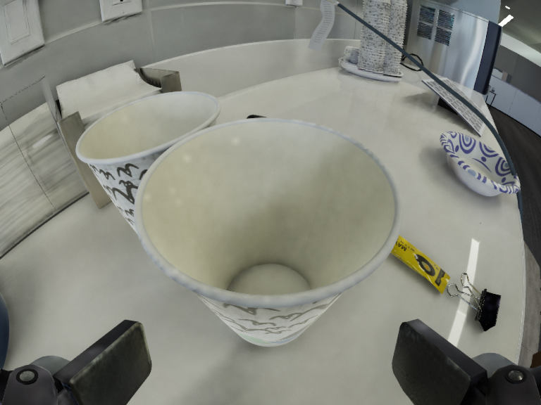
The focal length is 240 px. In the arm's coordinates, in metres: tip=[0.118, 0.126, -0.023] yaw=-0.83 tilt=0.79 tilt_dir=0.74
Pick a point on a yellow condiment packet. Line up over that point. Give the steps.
Yellow condiment packet: at (427, 268)
Where the gripper would land: (270, 363)
Offset right in the image: about 0.132 m
Offset up in the image: about 0.058 m
Image right, in the arm's axes = (cos(yaw), sin(yaw)) = (cos(-0.83), sin(-0.83)) = (0.675, -0.738)
Image up, in the arm's axes = (-sin(yaw), cos(yaw)) = (0.738, 0.675)
Move = offset right * image right + offset up * image up = 0.132 * (0.675, -0.738) + 0.058 * (0.738, 0.675) = (0.132, -0.058) m
Target = tip + move = (0.118, 0.126) + (0.132, -0.058) = (0.250, 0.068) m
Length of the move = sqrt(0.132^2 + (-0.058)^2) = 0.144 m
Already lined up (within 0.02 m)? 0.144 >= 0.02, so no
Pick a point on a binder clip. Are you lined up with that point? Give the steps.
Binder clip: at (489, 308)
Where the gripper would land: (270, 363)
Offset right in the image: about 0.182 m
Offset up in the image: about 0.007 m
Image right, in the arm's axes = (cos(yaw), sin(yaw)) = (cos(-0.83), sin(-0.83)) = (0.675, -0.738)
Image up, in the arm's axes = (-sin(yaw), cos(yaw)) = (0.738, 0.675)
Move = offset right * image right + offset up * image up = 0.182 * (0.675, -0.738) + 0.007 * (0.738, 0.675) = (0.128, -0.130) m
Target = tip + move = (0.118, 0.126) + (0.128, -0.130) = (0.246, -0.004) m
Length of the move = sqrt(0.128^2 + (-0.130)^2) = 0.182 m
Lined up (within 0.02 m)? 0.182 >= 0.02, so no
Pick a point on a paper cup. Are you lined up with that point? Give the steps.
Paper cup: at (319, 219)
Where the gripper would land: (270, 363)
Offset right in the image: about 0.027 m
Offset up in the image: about 0.065 m
Image right, in the arm's axes = (cos(yaw), sin(yaw)) = (cos(-0.83), sin(-0.83)) = (0.675, -0.738)
Image up, in the arm's axes = (-sin(yaw), cos(yaw)) = (0.738, 0.675)
Move = offset right * image right + offset up * image up = 0.027 * (0.675, -0.738) + 0.065 * (0.738, 0.675) = (0.066, 0.024) m
Target = tip + move = (0.118, 0.126) + (0.066, 0.024) = (0.184, 0.150) m
Length of the move = sqrt(0.066^2 + 0.024^2) = 0.070 m
Lined up (within 0.02 m)? 0.070 >= 0.02, so no
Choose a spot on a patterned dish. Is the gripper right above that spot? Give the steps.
Patterned dish: at (481, 164)
Where the gripper would land: (270, 363)
Offset right in the image: about 0.356 m
Offset up in the image: about 0.231 m
Image right, in the arm's axes = (cos(yaw), sin(yaw)) = (cos(-0.83), sin(-0.83)) = (0.675, -0.738)
Image up, in the arm's axes = (-sin(yaw), cos(yaw)) = (0.738, 0.675)
Move = offset right * image right + offset up * image up = 0.356 * (0.675, -0.738) + 0.231 * (0.738, 0.675) = (0.411, -0.107) m
Target = tip + move = (0.118, 0.126) + (0.411, -0.107) = (0.529, 0.019) m
Length of the move = sqrt(0.411^2 + (-0.107)^2) = 0.425 m
Lined up (within 0.02 m)? 0.425 >= 0.02, so no
